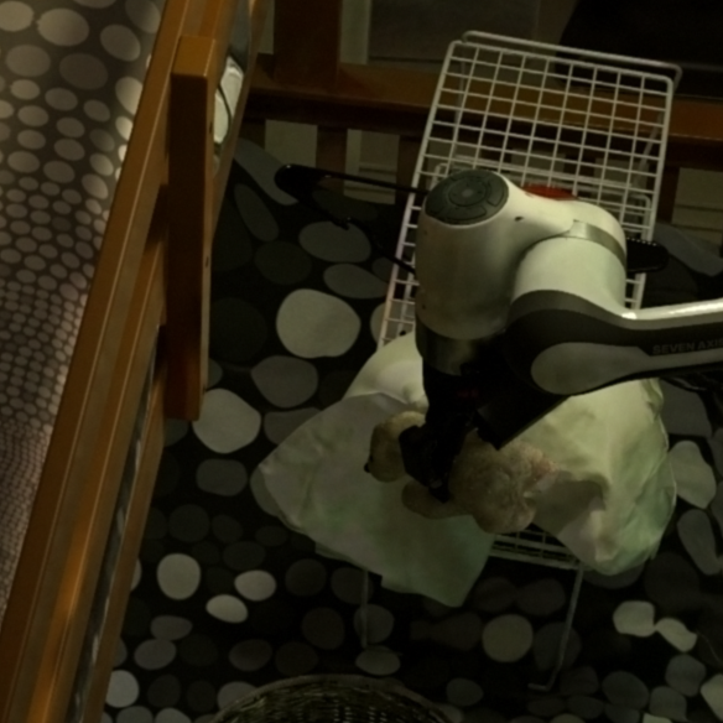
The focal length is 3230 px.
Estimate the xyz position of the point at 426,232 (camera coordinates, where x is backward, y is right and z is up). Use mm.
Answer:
(-2702, 54, 108)

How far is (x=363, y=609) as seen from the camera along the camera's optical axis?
11.138 feet

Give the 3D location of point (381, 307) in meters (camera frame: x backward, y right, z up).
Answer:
(-3.738, 0.024, 0.062)

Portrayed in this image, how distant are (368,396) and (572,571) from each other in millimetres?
456

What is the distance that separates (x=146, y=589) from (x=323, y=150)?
0.700m

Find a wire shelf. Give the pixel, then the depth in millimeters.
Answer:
[664, 136], 3454 millimeters

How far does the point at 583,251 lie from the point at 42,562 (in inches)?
28.87

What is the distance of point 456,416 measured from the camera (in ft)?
9.361

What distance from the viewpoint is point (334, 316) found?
147.01 inches

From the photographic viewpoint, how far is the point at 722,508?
3675mm

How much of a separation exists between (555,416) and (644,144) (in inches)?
31.52

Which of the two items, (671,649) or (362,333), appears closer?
(671,649)

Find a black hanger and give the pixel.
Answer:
(303, 180)

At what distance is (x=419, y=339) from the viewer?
2794 millimetres

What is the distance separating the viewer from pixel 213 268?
12.237 feet

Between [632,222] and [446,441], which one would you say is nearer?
[446,441]

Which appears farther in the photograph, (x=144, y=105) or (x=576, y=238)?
(x=576, y=238)

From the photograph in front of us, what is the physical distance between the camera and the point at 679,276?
12.504ft

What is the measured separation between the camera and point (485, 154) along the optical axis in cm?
387.0
